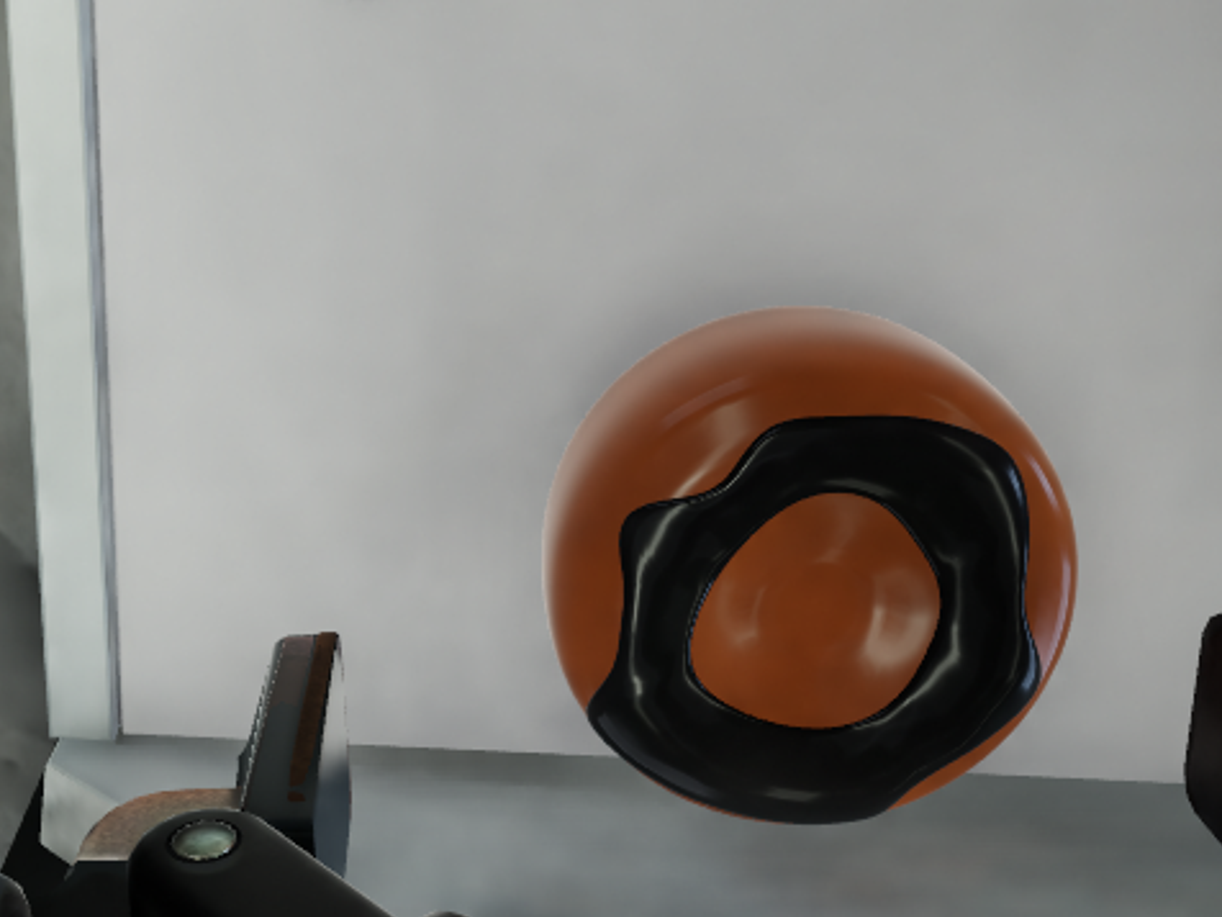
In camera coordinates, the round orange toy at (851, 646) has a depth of 17.4 centimetres.
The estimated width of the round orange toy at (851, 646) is 5.8 centimetres.
